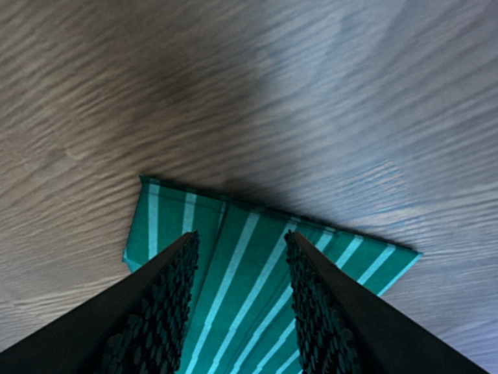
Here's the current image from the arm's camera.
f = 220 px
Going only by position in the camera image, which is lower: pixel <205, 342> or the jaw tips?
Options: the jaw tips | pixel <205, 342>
pixel <205, 342>
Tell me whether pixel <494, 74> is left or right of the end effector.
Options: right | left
right
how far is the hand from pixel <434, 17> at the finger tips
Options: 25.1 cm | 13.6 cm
13.6 cm
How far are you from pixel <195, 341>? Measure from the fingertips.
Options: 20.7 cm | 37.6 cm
20.7 cm
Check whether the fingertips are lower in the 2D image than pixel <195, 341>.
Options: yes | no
no
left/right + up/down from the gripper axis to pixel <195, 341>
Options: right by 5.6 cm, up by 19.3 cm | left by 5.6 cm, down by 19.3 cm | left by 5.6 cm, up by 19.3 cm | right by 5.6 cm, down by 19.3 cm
left by 5.6 cm, down by 19.3 cm
